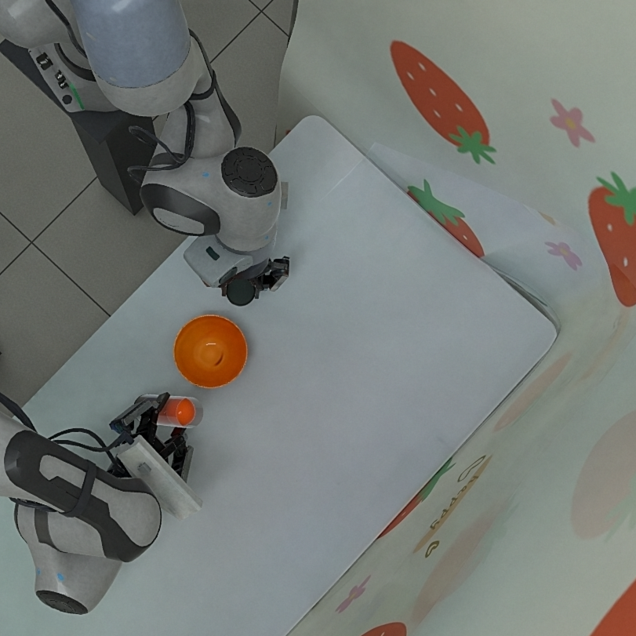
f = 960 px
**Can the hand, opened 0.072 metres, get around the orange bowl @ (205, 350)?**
No

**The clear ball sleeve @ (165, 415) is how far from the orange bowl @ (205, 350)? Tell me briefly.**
About 0.19 metres, straight-line.

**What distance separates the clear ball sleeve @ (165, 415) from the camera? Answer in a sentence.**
It's about 1.39 metres away.

